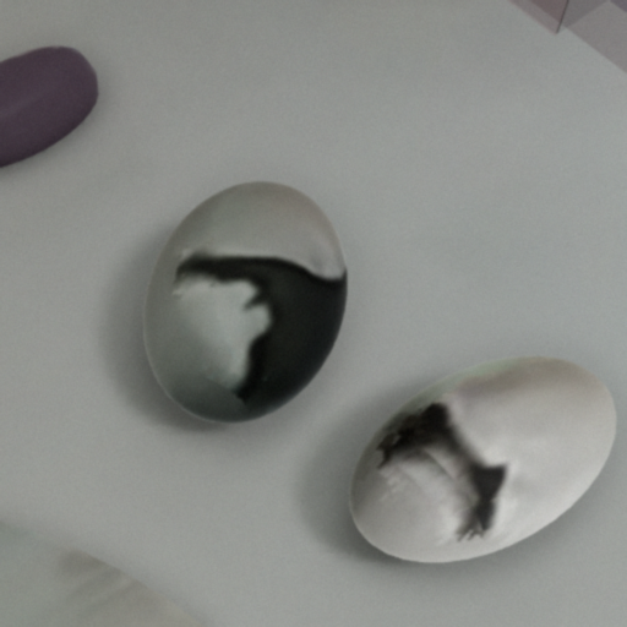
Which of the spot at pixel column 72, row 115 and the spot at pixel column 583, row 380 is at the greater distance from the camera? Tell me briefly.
The spot at pixel column 72, row 115 sits farther back.
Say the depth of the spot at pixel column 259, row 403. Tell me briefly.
Roughly 28.3 cm from the viewpoint.
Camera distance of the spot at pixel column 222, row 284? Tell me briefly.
27.8 cm, roughly.
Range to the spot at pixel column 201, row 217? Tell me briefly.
Roughly 29.3 cm.
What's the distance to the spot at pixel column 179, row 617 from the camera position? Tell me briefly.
Roughly 27.7 cm from the viewpoint.
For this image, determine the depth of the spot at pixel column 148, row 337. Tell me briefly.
Depth: 28.7 cm.
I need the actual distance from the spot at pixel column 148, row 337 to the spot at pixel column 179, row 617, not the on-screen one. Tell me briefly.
Roughly 6.8 cm.
